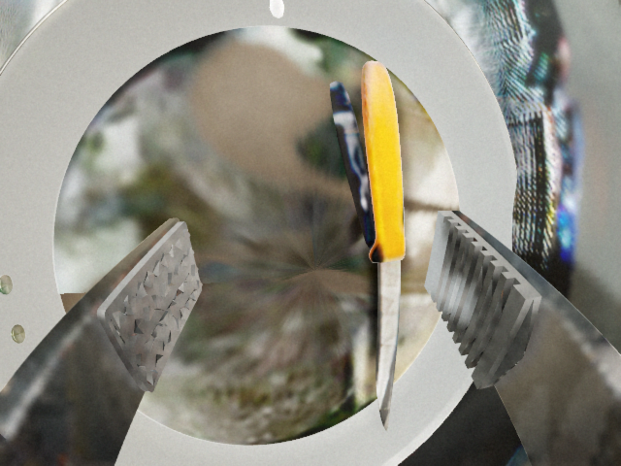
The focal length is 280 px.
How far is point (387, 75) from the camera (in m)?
0.120
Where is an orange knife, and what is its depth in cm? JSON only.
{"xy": [380, 146], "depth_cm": 12.2}
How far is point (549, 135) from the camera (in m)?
0.110
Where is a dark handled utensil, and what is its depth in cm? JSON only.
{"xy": [344, 137], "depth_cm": 12.1}
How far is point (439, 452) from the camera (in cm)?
15.3
